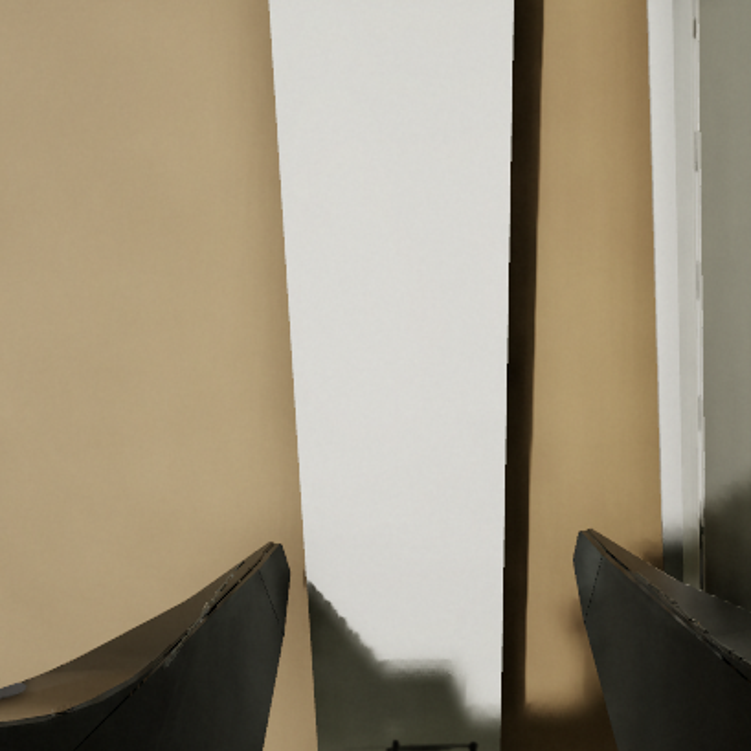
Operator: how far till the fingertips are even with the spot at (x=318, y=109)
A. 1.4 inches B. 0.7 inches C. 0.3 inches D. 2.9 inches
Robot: A
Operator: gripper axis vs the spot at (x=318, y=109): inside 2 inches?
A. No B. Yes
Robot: A
